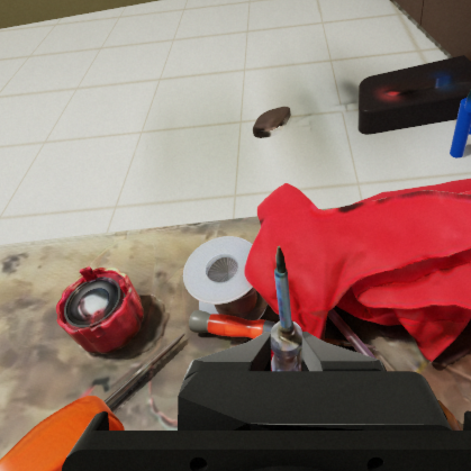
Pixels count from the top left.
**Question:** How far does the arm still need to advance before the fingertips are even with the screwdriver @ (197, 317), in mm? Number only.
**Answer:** 88

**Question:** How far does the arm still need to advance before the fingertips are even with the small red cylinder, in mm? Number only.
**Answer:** 83

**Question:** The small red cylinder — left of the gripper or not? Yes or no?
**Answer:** Yes

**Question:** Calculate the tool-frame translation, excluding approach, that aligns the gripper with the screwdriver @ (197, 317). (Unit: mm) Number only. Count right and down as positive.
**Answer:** -61, 30

